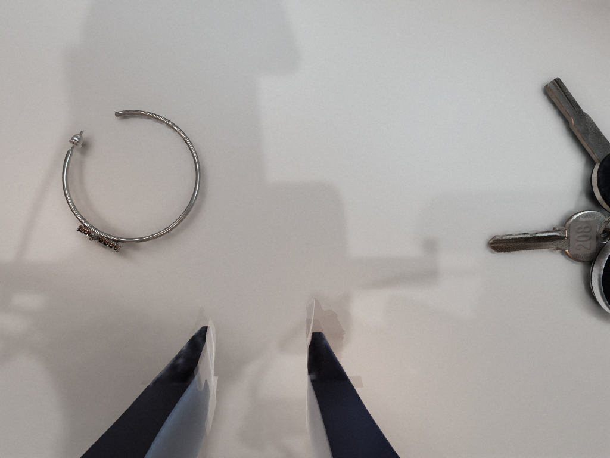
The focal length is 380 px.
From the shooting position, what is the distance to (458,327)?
162 millimetres

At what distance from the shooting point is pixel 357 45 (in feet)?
0.518

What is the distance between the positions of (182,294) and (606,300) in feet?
0.563

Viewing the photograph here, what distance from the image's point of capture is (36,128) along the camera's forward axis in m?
0.156

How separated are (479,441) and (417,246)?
88mm

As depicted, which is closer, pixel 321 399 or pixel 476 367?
pixel 321 399

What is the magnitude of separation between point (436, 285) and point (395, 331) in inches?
1.03

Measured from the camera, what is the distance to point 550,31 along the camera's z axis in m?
0.159

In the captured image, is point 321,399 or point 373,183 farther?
point 373,183

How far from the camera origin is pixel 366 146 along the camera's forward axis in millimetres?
159

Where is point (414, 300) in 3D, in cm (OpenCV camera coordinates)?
(4.6, 3.0, 16.1)

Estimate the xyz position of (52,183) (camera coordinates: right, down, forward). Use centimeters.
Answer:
(-10.3, -1.8, 15.7)

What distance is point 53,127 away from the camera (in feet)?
0.512

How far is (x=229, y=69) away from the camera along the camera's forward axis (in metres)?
0.157

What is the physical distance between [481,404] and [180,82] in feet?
0.605

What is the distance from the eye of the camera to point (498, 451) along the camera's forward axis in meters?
0.164

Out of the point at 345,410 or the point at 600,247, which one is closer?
the point at 345,410
